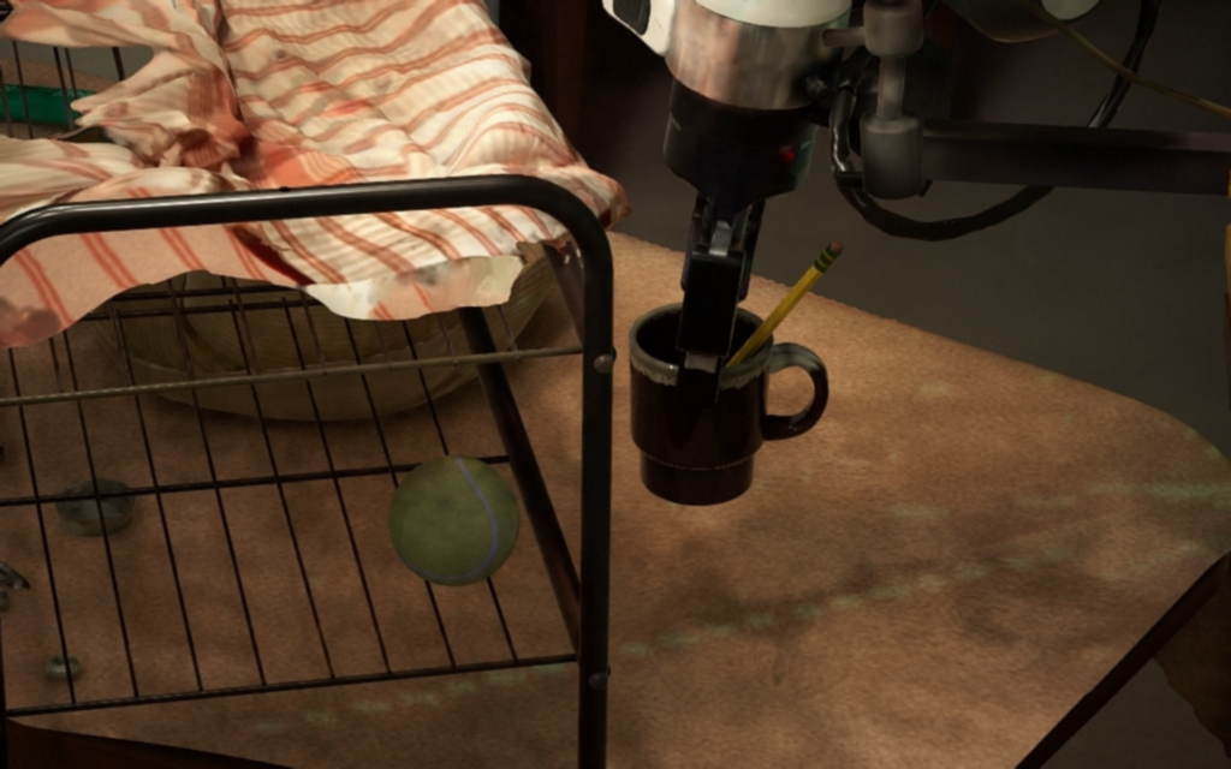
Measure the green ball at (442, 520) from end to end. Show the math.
Actual span ~ 6.4 cm
Edge pixels: (388, 520), (520, 520)
Apparent span = 520 - 388 = 132 px
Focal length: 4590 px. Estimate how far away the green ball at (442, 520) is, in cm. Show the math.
Distance = focal length * actual span / apparent span = 4590 * 6.4 / 132 = 222.5 cm
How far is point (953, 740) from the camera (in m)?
2.395
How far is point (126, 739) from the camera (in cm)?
237.8
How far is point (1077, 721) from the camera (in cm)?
245.1
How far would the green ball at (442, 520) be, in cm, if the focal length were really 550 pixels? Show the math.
Distance = focal length * actual span / apparent span = 550 * 6.4 / 132 = 26.7 cm
